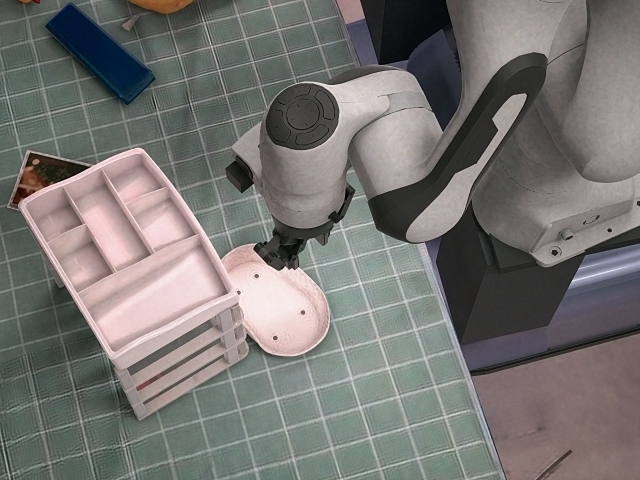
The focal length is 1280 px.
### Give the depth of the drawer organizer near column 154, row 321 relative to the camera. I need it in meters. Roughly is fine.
About 1.4 metres

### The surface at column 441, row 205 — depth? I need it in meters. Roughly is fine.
About 1.2 metres

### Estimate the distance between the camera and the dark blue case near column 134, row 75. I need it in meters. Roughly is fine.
About 1.7 metres

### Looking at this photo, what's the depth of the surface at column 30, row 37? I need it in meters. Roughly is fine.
About 1.8 metres

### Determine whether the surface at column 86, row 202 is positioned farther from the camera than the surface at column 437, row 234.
Yes

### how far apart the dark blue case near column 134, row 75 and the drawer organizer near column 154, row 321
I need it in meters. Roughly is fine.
About 0.4 metres

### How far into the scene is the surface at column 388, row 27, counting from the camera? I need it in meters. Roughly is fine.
About 2.0 metres

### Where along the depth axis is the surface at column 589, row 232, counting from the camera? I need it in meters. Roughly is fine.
About 1.6 metres

